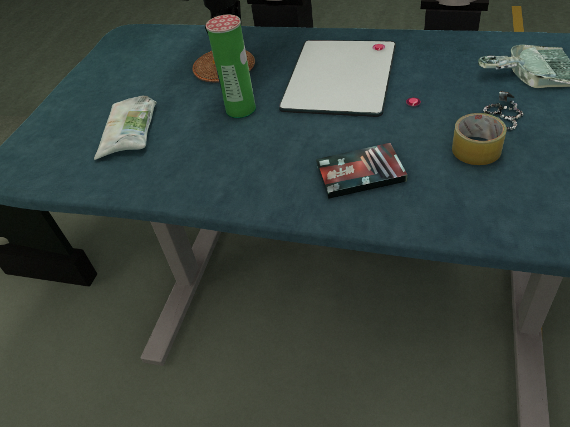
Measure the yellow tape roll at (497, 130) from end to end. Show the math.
True size: about 10.2 cm
Edges: (475, 165), (482, 113)
Apparent size = sqrt((482 - 475)^2 + (165 - 113)^2) = 52 px
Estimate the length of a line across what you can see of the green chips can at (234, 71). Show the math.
True size: about 6.6 cm
Edges: (217, 75), (248, 69)
Apparent size = sqrt((248 - 217)^2 + (75 - 69)^2) = 32 px
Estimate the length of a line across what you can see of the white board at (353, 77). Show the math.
True size: about 22.8 cm
Edges: (291, 74), (389, 79)
Apparent size = sqrt((389 - 291)^2 + (79 - 74)^2) = 98 px
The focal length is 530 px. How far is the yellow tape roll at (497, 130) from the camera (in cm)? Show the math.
Depth = focal length * true size / apparent size = 530 * 10.2 / 52 = 104.0 cm
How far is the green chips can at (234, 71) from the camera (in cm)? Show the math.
Depth = focal length * true size / apparent size = 530 * 6.6 / 32 = 109.3 cm
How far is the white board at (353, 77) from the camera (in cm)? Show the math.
Depth = focal length * true size / apparent size = 530 * 22.8 / 98 = 123.3 cm
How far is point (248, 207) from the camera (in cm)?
97.3
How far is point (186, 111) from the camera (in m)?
1.21
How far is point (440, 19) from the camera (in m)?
1.42
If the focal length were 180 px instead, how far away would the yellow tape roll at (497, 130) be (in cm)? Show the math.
Depth = focal length * true size / apparent size = 180 * 10.2 / 52 = 35.3 cm
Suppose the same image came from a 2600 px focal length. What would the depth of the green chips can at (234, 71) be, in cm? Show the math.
Depth = focal length * true size / apparent size = 2600 * 6.6 / 32 = 536.2 cm
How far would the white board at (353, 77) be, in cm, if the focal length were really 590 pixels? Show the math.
Depth = focal length * true size / apparent size = 590 * 22.8 / 98 = 137.3 cm
